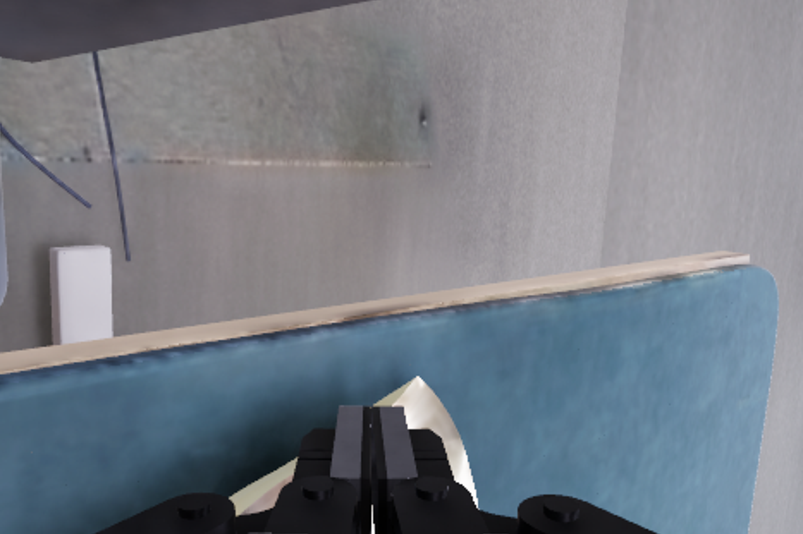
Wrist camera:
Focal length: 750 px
What's the left-right separation from the fingertips to the surface at (114, 361)? (Unit: mm) Number only. Use signs: + is right.
-69
how much sideways and how much vertical for the gripper to target the surface at (100, 522)
(Unit: mm) Number only. Use signs: + is right and down.
-72, 37
fingertips to the surface at (114, 361), forward component along the approach axis only? (Unit: mm) Number only.
48
